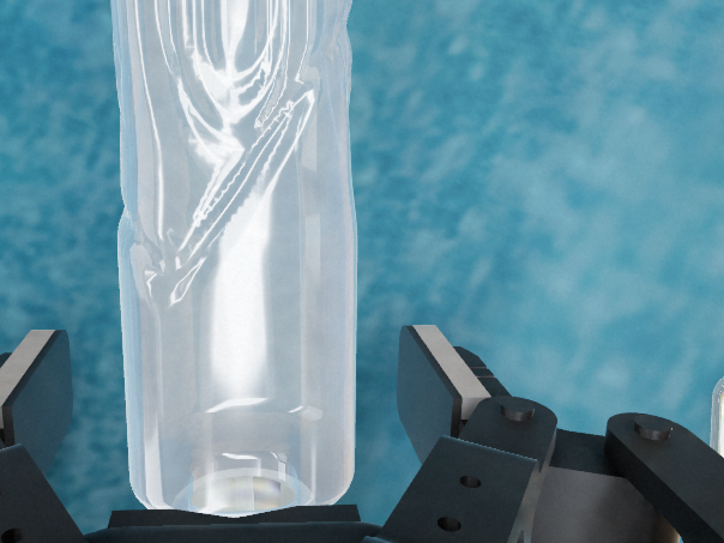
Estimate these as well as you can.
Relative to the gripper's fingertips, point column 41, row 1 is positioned 2 inches to the left, 3 inches up and 1 inch forward.
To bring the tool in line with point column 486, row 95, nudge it right.
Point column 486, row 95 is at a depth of 7 inches.
